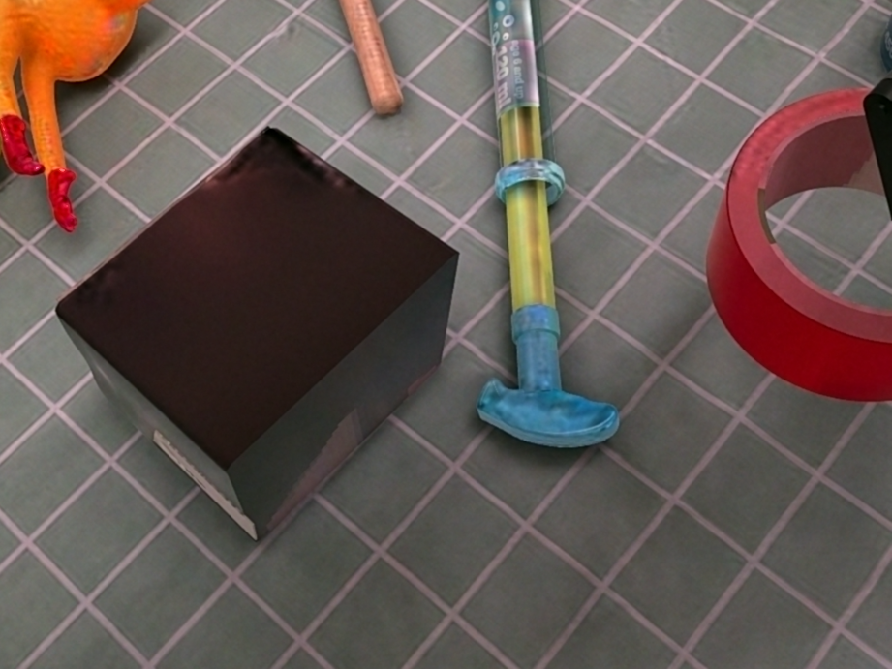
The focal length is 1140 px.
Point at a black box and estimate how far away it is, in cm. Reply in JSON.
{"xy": [322, 285], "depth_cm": 42.3}
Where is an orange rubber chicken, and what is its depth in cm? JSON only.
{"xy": [86, 20], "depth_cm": 56.1}
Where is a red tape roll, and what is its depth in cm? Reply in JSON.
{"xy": [849, 348], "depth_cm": 37.9}
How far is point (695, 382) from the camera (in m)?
0.496
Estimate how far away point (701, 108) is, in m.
0.566
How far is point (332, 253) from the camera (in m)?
0.429
